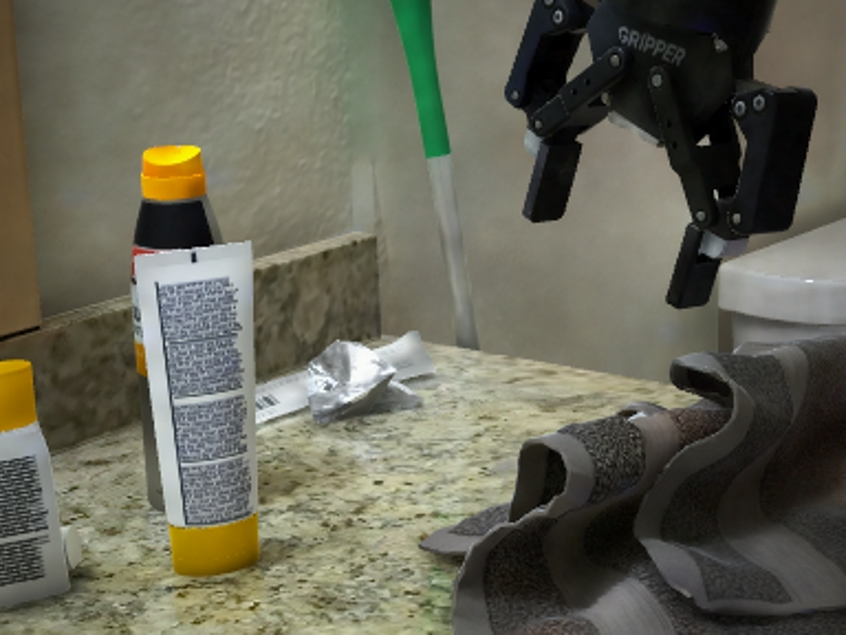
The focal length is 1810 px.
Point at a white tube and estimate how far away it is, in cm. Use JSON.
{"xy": [183, 336], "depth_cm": 86.8}
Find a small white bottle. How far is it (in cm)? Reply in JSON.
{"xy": [7, 479], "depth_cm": 84.3}
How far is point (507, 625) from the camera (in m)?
0.809
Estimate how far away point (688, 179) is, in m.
0.738
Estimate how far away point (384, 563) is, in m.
0.904
